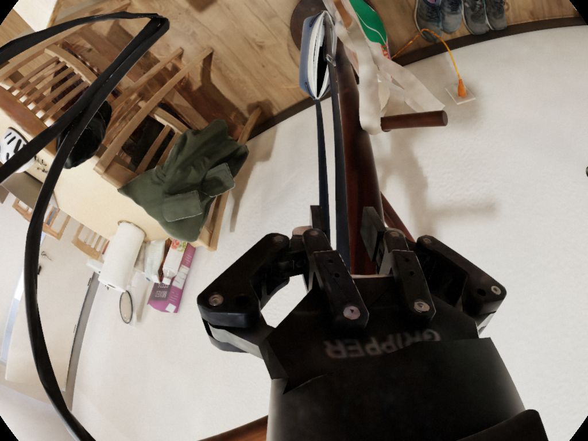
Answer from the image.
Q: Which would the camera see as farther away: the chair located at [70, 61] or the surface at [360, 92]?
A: The chair located at [70, 61].
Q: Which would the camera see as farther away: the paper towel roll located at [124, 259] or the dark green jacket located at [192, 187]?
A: The paper towel roll.
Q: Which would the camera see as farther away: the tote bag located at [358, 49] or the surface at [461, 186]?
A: The surface at [461, 186].
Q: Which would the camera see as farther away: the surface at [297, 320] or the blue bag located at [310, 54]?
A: The blue bag located at [310, 54].
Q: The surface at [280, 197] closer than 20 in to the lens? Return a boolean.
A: False
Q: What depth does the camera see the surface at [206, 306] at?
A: Approximately 3.1 in.
